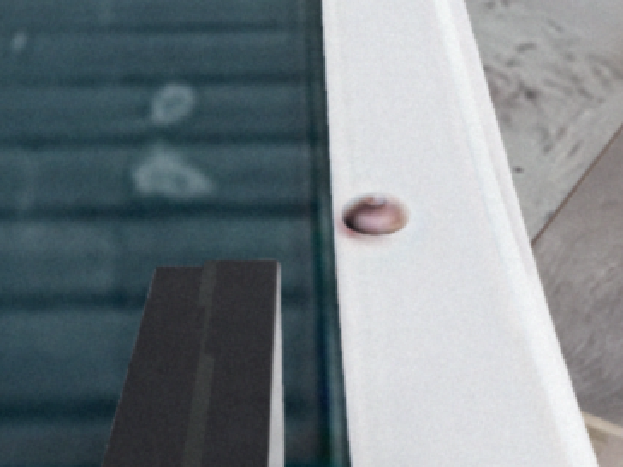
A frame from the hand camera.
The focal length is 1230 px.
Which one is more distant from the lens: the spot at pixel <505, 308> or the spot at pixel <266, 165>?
spot at pixel <266, 165>
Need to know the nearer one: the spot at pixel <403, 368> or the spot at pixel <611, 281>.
spot at pixel <403, 368>
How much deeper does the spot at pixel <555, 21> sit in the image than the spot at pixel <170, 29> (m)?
0.206
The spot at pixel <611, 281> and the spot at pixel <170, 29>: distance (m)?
1.298
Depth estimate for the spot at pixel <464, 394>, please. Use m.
0.127
